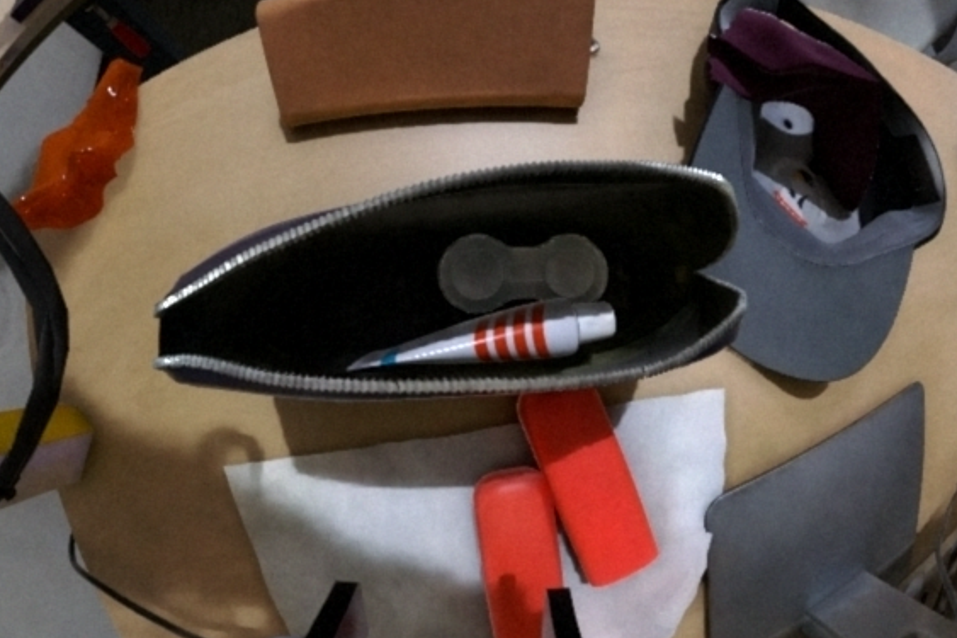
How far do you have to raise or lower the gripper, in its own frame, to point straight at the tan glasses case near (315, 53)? 8.5 inches up.
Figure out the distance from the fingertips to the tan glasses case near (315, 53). 9.2 inches.
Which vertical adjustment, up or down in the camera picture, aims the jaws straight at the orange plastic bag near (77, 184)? Up.
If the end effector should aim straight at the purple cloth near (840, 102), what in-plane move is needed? 8.5 inches right, then 8.5 inches up.
